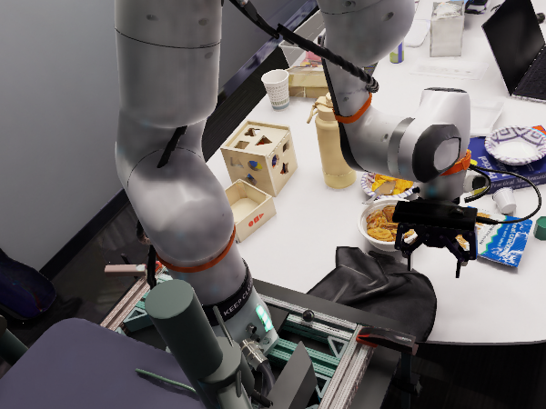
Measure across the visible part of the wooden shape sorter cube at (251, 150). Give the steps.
Actual span ≈ 22.4 cm
Opposite edges: (224, 141), (298, 167)
Span in pixels = √((298 - 224)² + (167 - 141)²) = 78 px
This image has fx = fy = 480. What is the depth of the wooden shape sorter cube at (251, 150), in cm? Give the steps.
Distance from the camera = focal length × actual span / span in pixels = 480 × 22.4 / 78 = 137.8 cm
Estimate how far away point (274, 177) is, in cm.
128.8
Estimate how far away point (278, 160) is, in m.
1.29
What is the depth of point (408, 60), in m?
1.72
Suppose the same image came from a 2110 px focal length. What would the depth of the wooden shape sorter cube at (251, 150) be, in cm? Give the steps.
Distance from the camera = focal length × actual span / span in pixels = 2110 × 22.4 / 78 = 605.9 cm
